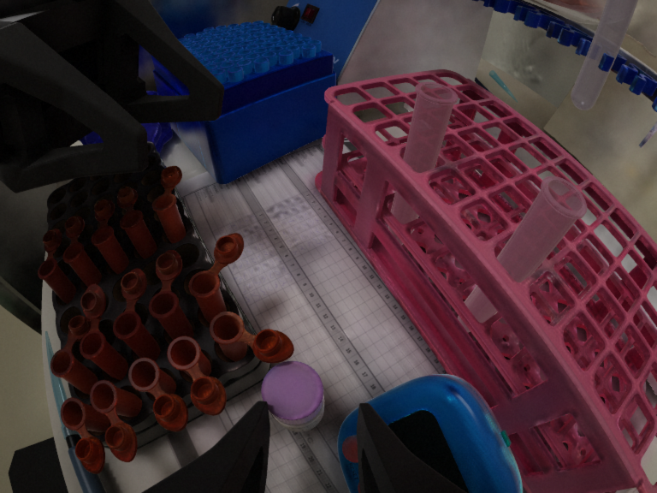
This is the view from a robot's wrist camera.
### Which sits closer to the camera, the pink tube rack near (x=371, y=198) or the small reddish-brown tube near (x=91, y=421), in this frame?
small reddish-brown tube

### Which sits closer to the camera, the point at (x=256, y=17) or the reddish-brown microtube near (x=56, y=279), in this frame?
reddish-brown microtube near (x=56, y=279)

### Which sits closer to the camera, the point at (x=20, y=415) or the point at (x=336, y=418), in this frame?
point at (x=336, y=418)

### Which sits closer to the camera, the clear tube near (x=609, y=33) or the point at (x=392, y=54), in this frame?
clear tube near (x=609, y=33)

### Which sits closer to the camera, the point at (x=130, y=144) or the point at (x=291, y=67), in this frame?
point at (x=130, y=144)

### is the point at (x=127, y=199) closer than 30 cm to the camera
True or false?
True

